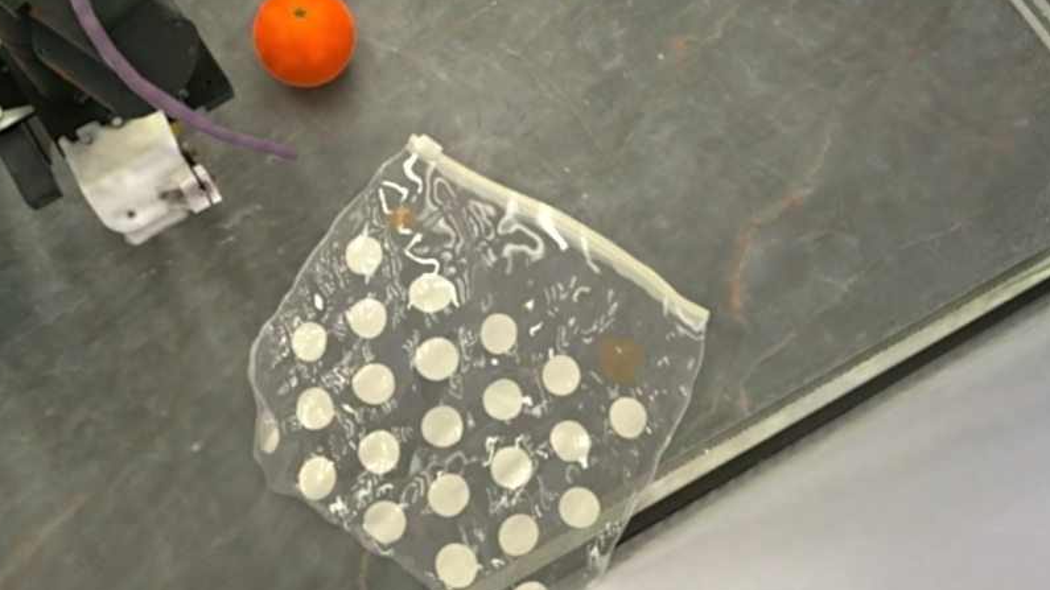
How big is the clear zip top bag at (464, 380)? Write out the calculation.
Real size ≈ 28.7 cm
Opposite edges: (298, 273), (642, 496)
Apparent size = √((642 - 298)² + (496 - 273)²) = 410 px
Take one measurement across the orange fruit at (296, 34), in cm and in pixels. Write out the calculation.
Real size ≈ 7.5 cm
Opposite edges: (253, 34), (355, 34)
Apparent size = 355 - 253 = 102 px
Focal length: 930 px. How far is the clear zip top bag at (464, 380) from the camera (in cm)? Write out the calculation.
Distance = focal length · real size / apparent size = 930 · 28.7 / 410 = 65.1 cm
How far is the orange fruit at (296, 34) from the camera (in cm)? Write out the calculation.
Distance = focal length · real size / apparent size = 930 · 7.5 / 102 = 68.4 cm
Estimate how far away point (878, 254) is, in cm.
70.0
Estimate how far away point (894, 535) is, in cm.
38.9
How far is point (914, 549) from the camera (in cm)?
35.8
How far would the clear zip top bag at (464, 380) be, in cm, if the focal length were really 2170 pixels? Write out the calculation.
Distance = focal length · real size / apparent size = 2170 · 28.7 / 410 = 151.9 cm
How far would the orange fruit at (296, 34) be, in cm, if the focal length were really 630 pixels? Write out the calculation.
Distance = focal length · real size / apparent size = 630 · 7.5 / 102 = 46.3 cm
